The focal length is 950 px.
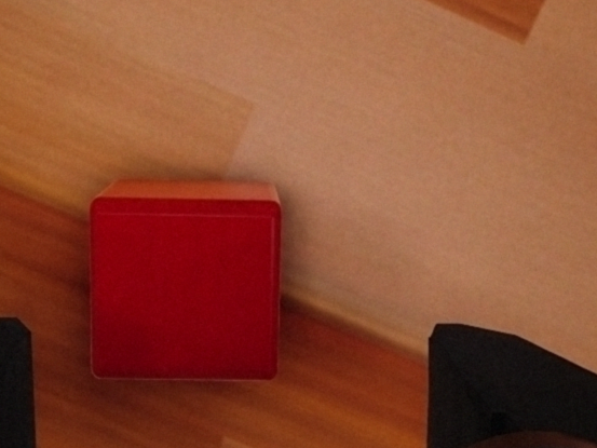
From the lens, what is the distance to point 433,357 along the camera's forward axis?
12.1 centimetres

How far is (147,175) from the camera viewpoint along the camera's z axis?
6.83 inches

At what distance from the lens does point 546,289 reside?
7.13 inches

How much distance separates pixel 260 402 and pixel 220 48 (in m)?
0.067

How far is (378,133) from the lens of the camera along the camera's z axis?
0.574ft

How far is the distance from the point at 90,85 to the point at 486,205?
7.6 cm

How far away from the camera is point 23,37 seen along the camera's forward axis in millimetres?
169

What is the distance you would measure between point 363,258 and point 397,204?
0.012 metres

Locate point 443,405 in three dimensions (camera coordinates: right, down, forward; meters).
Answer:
(0.017, 0.022, 0.115)

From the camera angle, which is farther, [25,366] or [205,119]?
[205,119]

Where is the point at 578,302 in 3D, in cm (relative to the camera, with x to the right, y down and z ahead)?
(5.3, 1.5, 18.2)

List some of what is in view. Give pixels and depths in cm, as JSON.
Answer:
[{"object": "red block", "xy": [186, 262], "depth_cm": 14.6}]

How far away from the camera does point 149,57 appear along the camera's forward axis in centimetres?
17.1

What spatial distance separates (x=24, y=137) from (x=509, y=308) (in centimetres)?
9.6

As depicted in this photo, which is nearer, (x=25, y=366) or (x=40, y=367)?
(x=25, y=366)

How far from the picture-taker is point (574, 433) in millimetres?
86

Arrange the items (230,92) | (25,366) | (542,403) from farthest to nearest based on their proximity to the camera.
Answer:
(230,92) → (25,366) → (542,403)

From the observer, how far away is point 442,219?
178 mm
